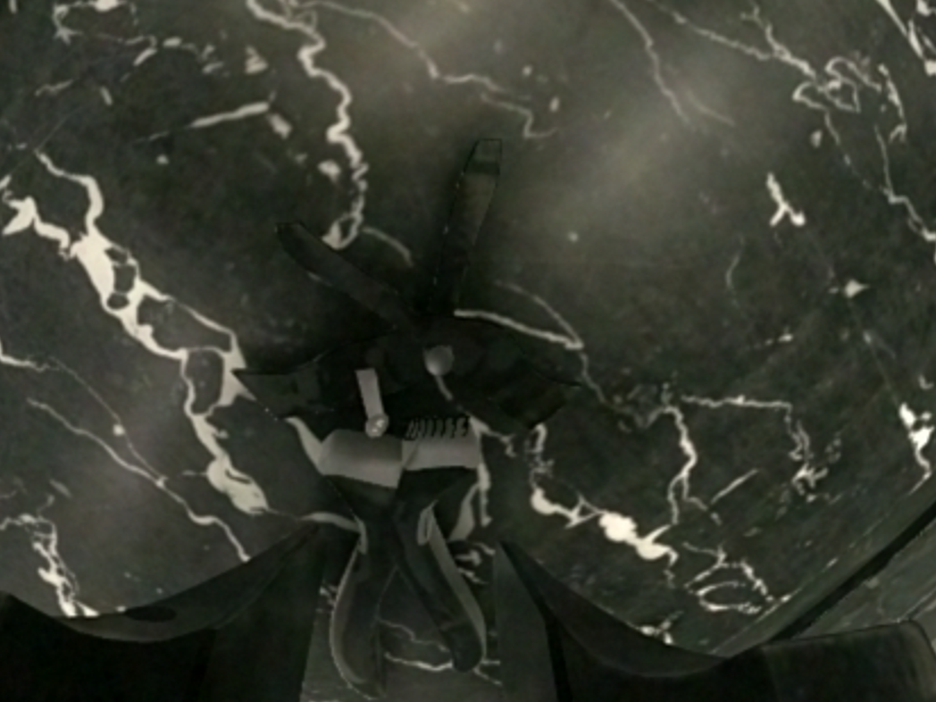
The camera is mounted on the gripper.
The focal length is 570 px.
### Is the tool tip left of the surface at 873,12? (yes/no)
yes

### fingertips—the pliers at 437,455 distance? Tell me briefly.
Approximately 24 millimetres.

### With 110 millimetres more along my pointing direction, would I still be short of the surface at 873,12? (yes/no)
no

